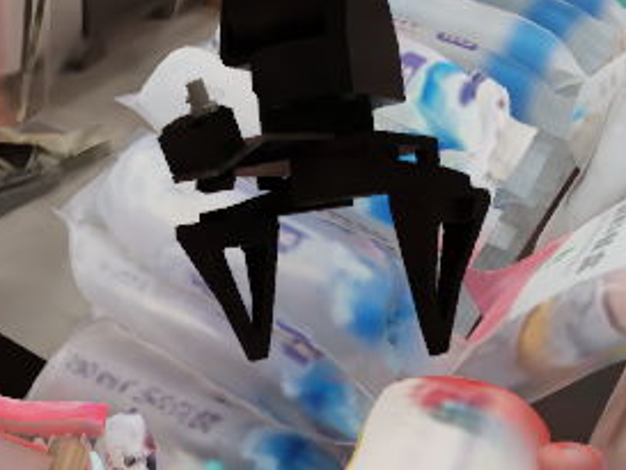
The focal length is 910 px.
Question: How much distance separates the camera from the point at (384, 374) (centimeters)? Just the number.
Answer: 54.5

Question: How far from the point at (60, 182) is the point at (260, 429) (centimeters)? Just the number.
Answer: 156.3

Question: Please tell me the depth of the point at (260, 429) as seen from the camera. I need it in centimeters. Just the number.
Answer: 60.6

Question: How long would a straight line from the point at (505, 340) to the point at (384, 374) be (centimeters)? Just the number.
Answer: 7.6

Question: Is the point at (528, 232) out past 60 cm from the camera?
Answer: Yes

